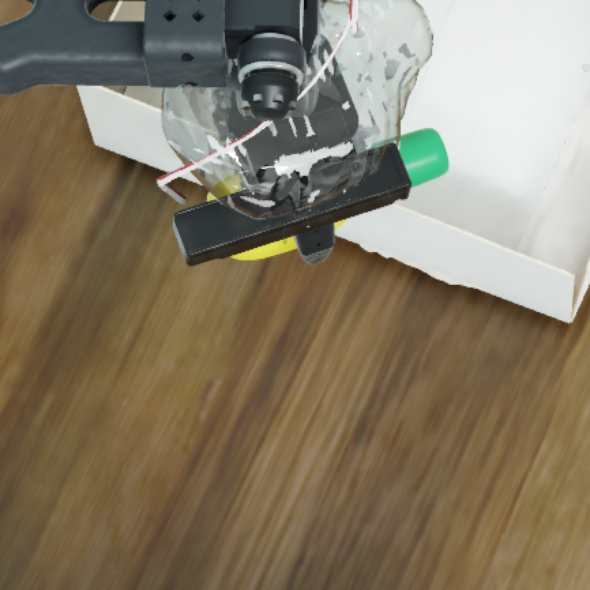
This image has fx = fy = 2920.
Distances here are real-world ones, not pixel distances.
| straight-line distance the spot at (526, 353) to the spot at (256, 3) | 0.29 m |
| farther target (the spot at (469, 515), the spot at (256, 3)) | The spot at (469, 515) |
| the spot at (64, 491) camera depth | 1.24 m |
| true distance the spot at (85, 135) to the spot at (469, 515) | 0.25 m |
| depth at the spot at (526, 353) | 1.25 m |
